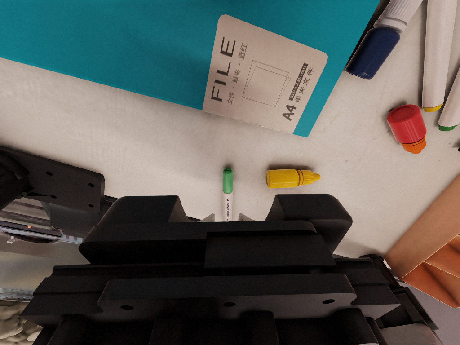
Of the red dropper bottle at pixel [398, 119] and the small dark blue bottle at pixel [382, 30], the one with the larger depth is the red dropper bottle.
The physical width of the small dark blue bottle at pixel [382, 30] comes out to 2.1 cm.
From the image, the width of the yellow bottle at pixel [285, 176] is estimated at 2.1 cm.
